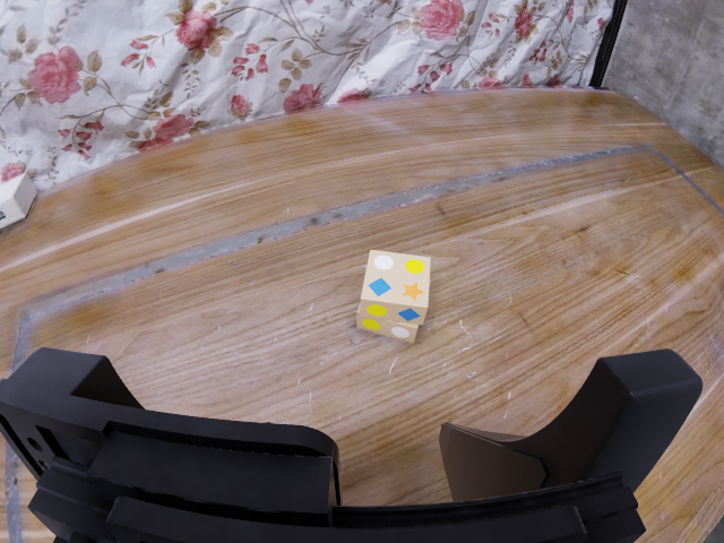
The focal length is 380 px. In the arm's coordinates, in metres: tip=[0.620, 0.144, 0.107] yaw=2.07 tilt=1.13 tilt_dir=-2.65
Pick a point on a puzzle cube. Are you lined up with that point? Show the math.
Puzzle cube: at (401, 301)
Going straight down, the gripper lands at: (357, 472)
Offset right in the image ≈ 0.030 m
Offset up in the image ≈ 0.112 m
Image right, in the arm's axes = (cos(yaw), sin(yaw)) = (cos(2.07), sin(2.07)) = (-0.479, 0.878)
Image up, in the arm's axes = (-sin(yaw), cos(yaw)) = (-0.878, -0.479)
Move = offset right × image right + offset up × image up = 0.030 × (-0.479, 0.878) + 0.112 × (-0.878, -0.479) = (-0.113, -0.027) m
New position = tip + move = (0.620, 0.144) + (-0.113, -0.027) = (0.507, 0.117) m
Length of the move = √((-0.113)² + (-0.027)²) = 0.116 m
Lined up (within 0.02 m)? 0.116 ≥ 0.02, so no
